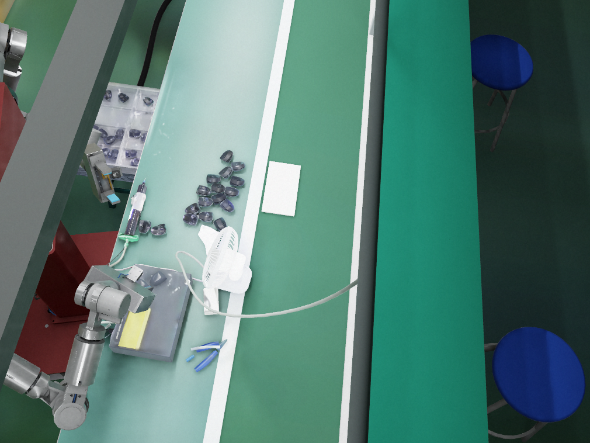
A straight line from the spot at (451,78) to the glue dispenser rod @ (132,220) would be 1.24m long.
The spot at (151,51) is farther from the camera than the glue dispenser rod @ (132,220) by 1.29m.
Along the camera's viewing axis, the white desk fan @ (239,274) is 1.55m out.
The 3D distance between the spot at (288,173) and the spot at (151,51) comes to 1.54m.
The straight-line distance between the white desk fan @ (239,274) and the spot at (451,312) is 0.62m.
